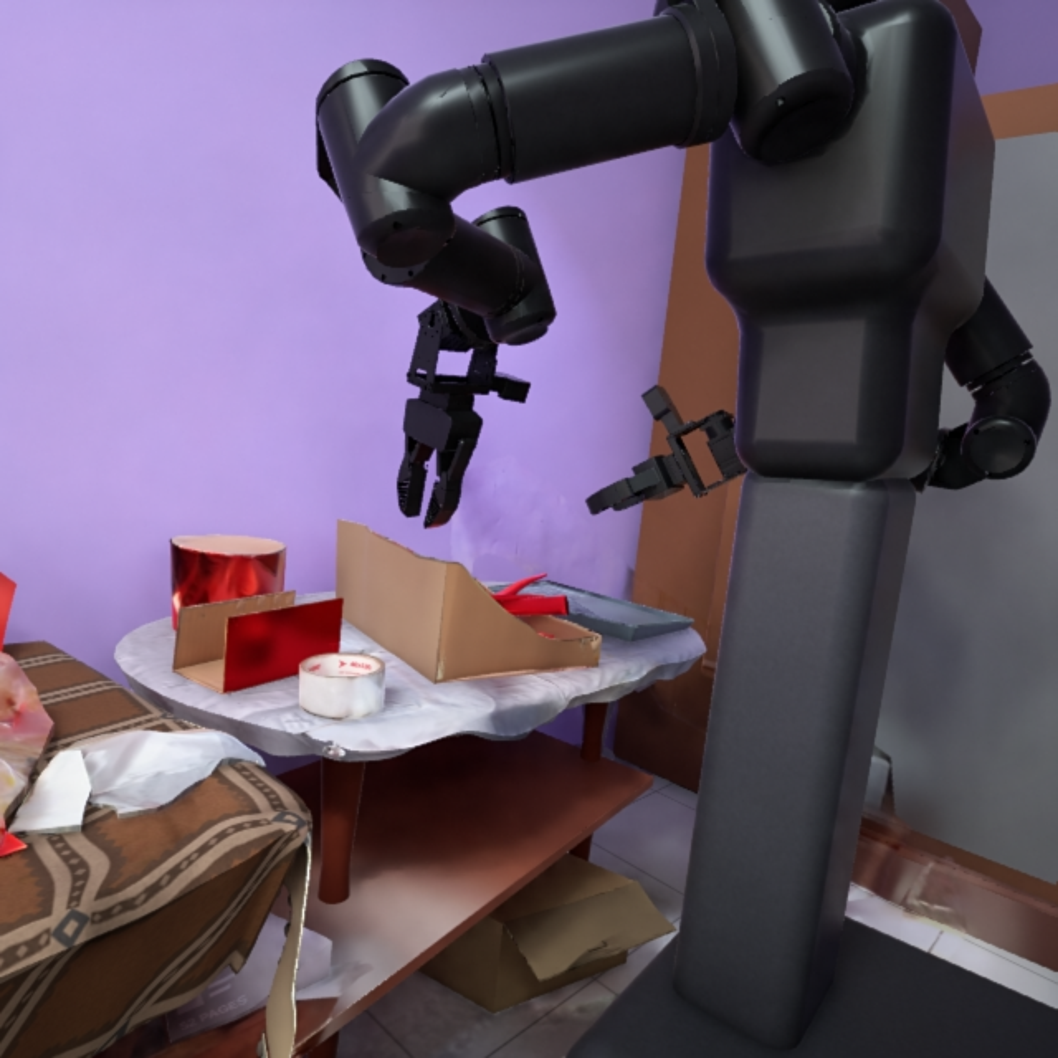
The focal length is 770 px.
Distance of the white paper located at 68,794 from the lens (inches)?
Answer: 22.5
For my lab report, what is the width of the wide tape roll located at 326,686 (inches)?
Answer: 3.3
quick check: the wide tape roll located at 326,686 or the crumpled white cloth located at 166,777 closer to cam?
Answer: crumpled white cloth
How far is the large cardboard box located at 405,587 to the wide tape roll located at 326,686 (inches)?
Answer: 7.9
